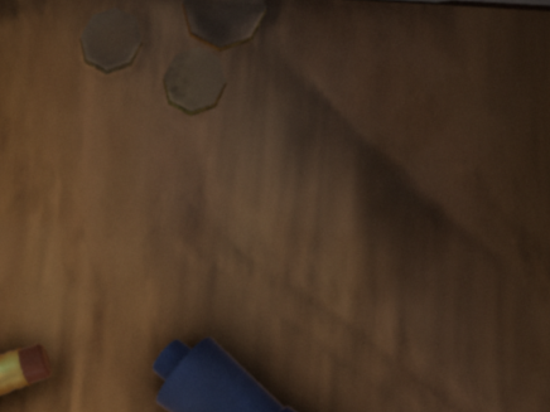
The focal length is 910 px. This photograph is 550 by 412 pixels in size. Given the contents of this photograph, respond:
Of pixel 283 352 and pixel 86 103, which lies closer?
pixel 283 352

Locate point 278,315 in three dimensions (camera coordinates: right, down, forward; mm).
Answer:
(1, 26, 214)

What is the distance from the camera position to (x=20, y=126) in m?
0.23

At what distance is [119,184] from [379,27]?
7.9cm

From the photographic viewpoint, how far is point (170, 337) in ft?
0.70

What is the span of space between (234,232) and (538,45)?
94mm

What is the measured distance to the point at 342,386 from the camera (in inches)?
8.23

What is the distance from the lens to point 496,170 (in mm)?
225

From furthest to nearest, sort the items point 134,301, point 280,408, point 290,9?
point 290,9, point 134,301, point 280,408

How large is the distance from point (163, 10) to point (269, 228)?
67mm

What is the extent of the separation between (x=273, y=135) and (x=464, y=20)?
60mm

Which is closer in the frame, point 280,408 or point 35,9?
point 280,408

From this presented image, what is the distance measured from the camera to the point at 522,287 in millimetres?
216

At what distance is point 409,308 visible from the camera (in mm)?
215

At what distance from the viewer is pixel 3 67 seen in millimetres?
236

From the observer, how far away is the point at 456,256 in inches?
8.60

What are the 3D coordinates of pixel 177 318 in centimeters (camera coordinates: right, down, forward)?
(-2.3, 2.7, 21.5)
